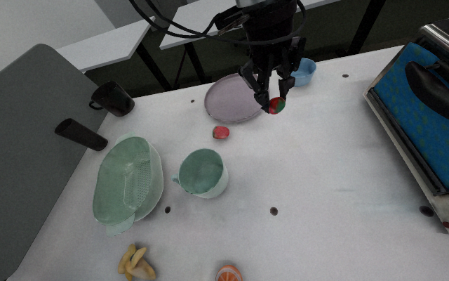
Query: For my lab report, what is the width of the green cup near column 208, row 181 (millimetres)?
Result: It's about 140 mm across.
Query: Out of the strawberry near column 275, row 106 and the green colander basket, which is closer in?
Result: The closer one is the strawberry.
